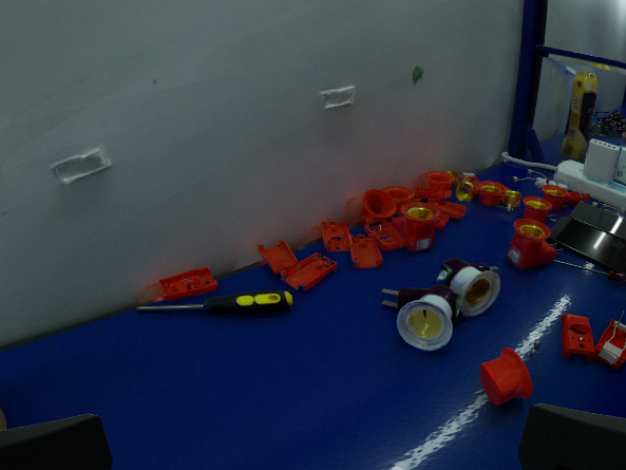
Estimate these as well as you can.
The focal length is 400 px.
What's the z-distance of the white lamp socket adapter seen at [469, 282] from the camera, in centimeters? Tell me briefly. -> 32.4 cm or so.
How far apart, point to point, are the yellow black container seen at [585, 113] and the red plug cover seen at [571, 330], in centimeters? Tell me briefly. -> Approximately 57.2 cm.
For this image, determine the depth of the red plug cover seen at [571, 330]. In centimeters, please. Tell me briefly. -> The red plug cover seen at [571, 330] sits about 30.1 cm away.
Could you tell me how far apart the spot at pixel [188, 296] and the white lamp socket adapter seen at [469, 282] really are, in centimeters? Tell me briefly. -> ~25.3 cm
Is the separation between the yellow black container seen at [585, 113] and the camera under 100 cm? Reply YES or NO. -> YES
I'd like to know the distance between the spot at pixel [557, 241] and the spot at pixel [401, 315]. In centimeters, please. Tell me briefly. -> Just about 26.5 cm.
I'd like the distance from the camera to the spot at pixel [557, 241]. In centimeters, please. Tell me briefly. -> About 43.2 cm.
